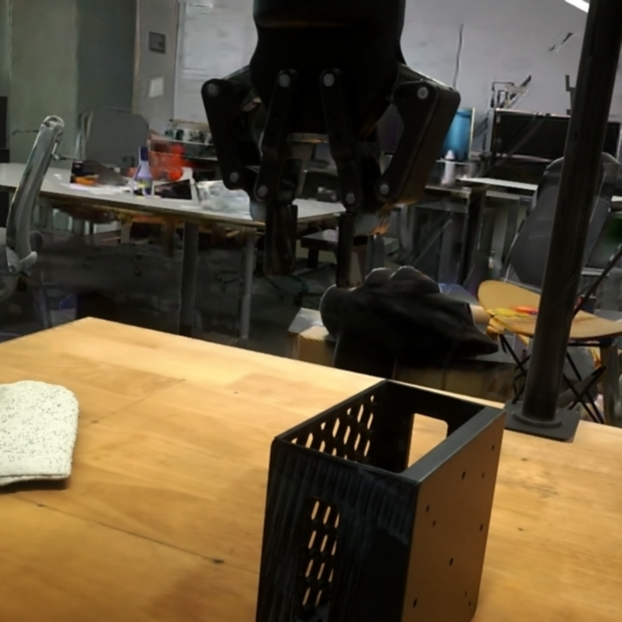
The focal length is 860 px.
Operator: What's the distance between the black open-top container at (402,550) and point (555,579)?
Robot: about 234 mm
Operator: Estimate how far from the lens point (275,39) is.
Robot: about 429 mm
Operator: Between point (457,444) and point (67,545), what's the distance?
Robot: about 280 mm
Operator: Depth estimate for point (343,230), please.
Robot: about 424 mm
